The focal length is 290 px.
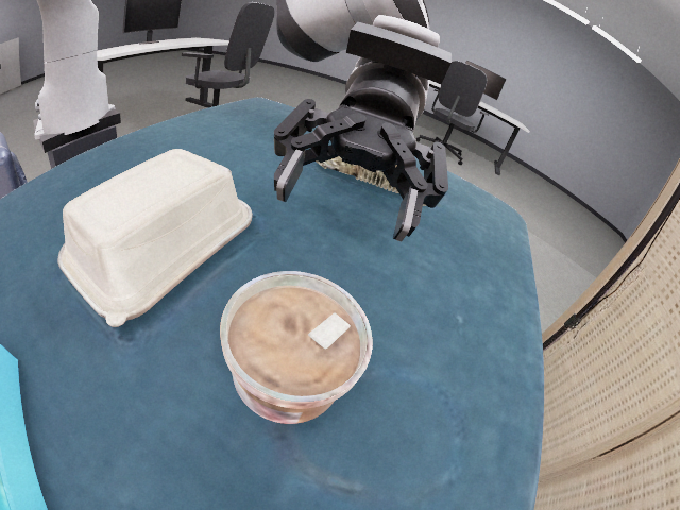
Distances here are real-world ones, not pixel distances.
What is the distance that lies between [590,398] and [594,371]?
0.081 metres

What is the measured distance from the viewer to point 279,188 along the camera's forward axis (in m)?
0.202

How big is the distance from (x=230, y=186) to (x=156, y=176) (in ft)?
0.233

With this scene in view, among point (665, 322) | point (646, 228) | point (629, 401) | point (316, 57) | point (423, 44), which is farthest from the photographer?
point (646, 228)

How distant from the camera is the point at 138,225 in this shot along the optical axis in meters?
0.174

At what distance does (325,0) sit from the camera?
0.237 m

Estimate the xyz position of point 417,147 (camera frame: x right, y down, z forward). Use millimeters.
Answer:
(69, -97, 246)

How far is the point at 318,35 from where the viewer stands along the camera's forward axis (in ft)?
0.897

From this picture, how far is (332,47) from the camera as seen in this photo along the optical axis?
29.4 cm

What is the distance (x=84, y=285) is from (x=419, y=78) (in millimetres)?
359

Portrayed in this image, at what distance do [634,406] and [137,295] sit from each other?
0.949 m

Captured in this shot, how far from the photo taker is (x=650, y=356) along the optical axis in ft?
1.279

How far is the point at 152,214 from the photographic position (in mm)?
185

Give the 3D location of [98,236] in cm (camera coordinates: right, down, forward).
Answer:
(-16.8, -1.3, 15.5)

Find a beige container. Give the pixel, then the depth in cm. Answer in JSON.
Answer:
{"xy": [119, 224], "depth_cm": 17.1}

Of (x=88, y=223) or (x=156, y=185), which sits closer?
(x=88, y=223)

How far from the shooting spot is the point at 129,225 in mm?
171

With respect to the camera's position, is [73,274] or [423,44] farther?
[423,44]
